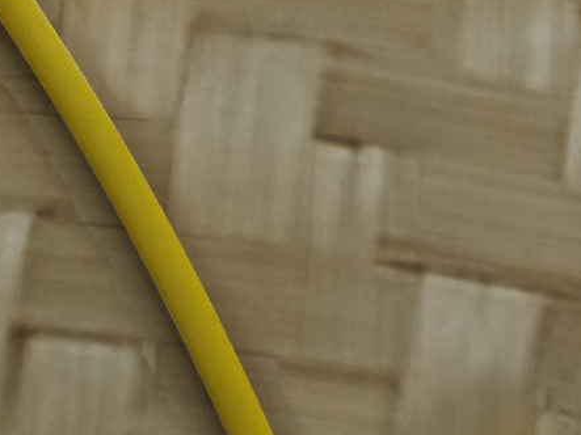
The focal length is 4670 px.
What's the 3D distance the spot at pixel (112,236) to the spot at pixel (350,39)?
The direct distance between the spot at pixel (112,236) and the spot at pixel (350,39) works out to 39 mm.

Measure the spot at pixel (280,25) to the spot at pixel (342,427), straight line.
In the real scene, the spot at pixel (280,25) and the spot at pixel (342,427) are separated by 52 mm, point to point.

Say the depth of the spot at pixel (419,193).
The z-distance from the camera to the spot at pixel (419,193) is 510 mm.

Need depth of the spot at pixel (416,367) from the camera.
The picture puts the spot at pixel (416,367) at a depth of 498 mm.

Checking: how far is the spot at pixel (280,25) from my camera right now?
From where the picture was taken, the spot at pixel (280,25) is about 521 mm away.

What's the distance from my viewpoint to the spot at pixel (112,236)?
The depth of the spot at pixel (112,236) is 502 mm.

